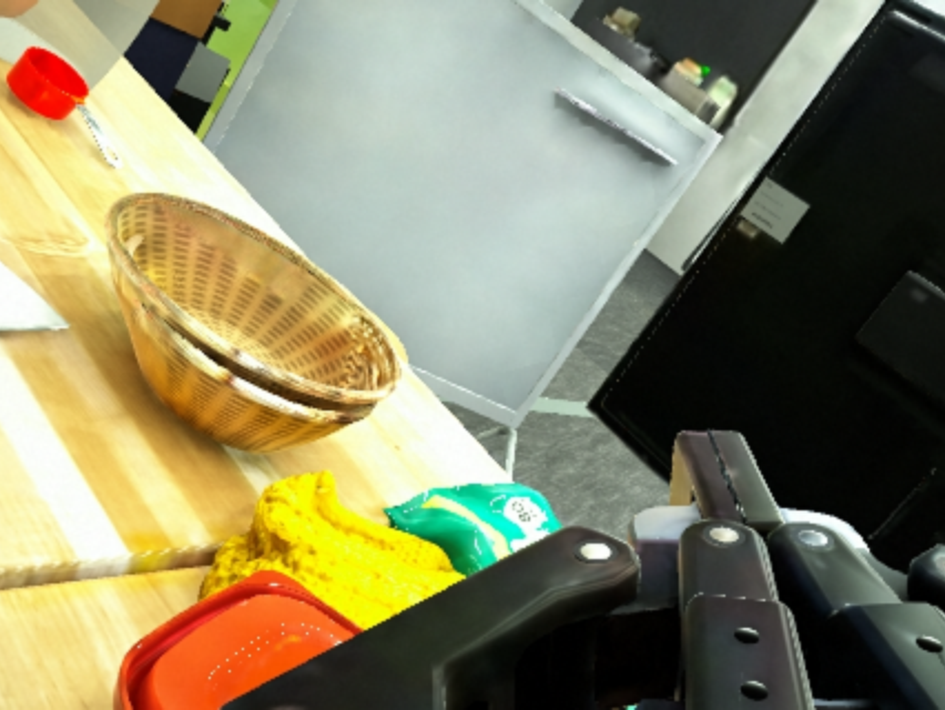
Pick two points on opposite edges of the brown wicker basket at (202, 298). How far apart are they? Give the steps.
Actual span ≈ 20.8 cm
Opposite edges: (104, 230), (401, 379)
Apparent span = √((401 - 104)² + (379 - 230)²) = 332 px
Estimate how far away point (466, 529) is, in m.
0.58
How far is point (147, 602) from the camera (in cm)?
43.8
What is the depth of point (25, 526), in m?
0.43
